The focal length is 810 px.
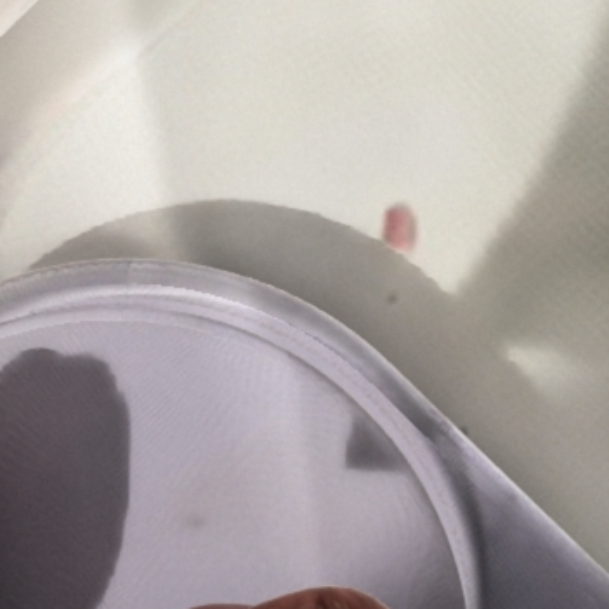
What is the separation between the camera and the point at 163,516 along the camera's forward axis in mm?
167

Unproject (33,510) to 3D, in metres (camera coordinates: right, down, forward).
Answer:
(-0.055, 0.042, 0.167)

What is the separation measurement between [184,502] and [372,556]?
39 mm

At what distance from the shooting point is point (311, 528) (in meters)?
0.167

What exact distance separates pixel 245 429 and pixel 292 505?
1.8cm

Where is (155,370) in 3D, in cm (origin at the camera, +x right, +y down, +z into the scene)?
(-3.1, 1.4, 16.8)

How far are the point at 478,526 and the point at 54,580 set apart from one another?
8.9 cm

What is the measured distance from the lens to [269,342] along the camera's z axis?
170 millimetres

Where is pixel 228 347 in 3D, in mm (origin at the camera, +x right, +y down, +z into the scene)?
(-16, 9, 168)

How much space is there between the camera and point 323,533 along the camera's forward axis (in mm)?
166

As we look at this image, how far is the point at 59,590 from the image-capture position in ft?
0.548

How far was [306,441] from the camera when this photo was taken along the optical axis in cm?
16.7

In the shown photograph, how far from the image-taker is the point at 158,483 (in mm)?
167

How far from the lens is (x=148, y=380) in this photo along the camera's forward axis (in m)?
0.168

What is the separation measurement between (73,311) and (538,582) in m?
0.115

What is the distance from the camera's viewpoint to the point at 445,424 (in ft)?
0.588
